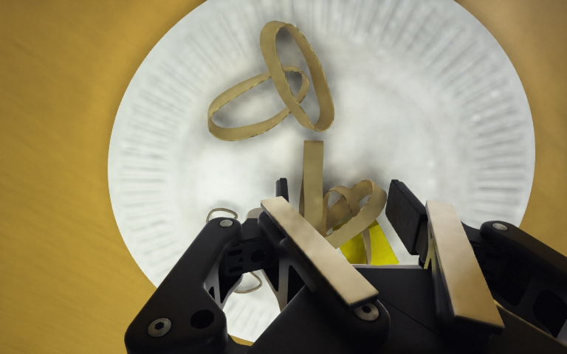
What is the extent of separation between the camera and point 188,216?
17.8 centimetres

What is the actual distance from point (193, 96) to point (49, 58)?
0.076 m

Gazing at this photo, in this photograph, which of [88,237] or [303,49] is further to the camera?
[88,237]

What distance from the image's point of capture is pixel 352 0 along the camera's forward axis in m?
0.129

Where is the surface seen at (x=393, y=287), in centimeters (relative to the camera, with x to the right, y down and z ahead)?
(3.3, 3.3, 9.0)

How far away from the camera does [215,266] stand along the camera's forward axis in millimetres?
98

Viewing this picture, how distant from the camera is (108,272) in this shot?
202 millimetres

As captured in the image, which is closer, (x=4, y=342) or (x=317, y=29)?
(x=317, y=29)

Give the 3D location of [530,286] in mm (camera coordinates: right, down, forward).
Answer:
(85, 38, 104)

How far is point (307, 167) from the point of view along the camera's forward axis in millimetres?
154

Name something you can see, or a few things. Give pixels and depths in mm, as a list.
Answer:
- thick rubber band [269,58]: 129 mm

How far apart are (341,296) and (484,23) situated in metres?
0.154

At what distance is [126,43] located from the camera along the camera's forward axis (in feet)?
0.487

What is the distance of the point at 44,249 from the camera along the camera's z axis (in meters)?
0.194

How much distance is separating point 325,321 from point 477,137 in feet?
0.438

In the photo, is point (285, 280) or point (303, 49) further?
point (303, 49)

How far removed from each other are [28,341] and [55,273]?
73 mm

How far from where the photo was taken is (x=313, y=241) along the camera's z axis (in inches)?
3.69
